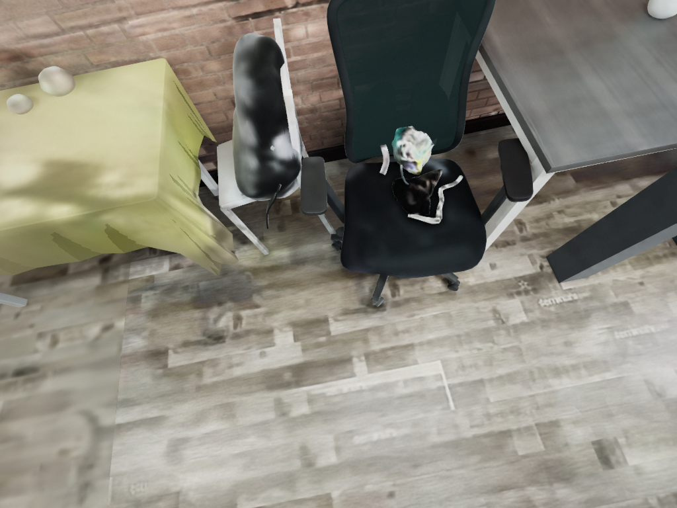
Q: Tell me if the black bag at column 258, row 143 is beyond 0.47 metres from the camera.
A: Yes
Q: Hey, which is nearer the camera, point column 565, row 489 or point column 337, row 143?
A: Point column 565, row 489 is in front.
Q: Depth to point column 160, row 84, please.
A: Looks like 1.09 metres.
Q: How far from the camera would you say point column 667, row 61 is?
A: Its depth is about 0.96 metres.
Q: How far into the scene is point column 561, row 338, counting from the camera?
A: Close to 1.38 metres.
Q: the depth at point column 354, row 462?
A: I'd estimate 1.26 metres.
